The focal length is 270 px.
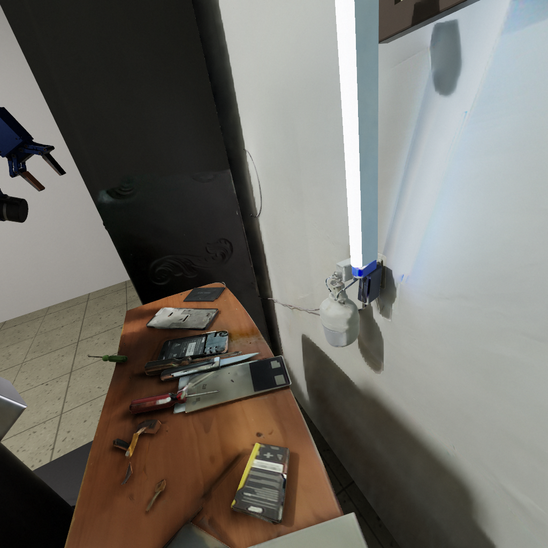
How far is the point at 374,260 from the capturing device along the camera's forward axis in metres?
0.43

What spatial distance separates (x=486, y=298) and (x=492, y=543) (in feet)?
1.47

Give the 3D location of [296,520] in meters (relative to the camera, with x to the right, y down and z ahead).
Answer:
(0.022, 0.241, 0.267)

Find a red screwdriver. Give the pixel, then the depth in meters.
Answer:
(139, 405), 0.396 meters

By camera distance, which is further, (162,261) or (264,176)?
(162,261)

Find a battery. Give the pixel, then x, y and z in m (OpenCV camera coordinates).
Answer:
(267,474), at (-0.007, 0.217, 0.293)

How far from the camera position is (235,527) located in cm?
26.9

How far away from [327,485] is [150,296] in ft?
2.43

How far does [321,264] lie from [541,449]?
17.43 inches

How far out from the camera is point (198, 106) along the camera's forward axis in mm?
731

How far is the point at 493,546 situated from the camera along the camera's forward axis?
1.478 ft

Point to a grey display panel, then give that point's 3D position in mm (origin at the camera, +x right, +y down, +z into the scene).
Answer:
(229, 384), at (-68, 170, 419)

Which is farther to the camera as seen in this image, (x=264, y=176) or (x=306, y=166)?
(x=264, y=176)

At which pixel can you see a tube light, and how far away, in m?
(352, 14), 0.246 m

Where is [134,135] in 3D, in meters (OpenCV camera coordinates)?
(-0.356, -0.353, 0.695)

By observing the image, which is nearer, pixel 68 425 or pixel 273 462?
pixel 273 462

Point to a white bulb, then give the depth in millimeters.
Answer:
[336, 324], 498 millimeters

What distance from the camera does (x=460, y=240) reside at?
1.074ft

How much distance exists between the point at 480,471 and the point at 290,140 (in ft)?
2.23

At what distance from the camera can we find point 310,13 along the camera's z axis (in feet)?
1.39

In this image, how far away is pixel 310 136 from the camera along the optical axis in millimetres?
521

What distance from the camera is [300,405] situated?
3.982 feet
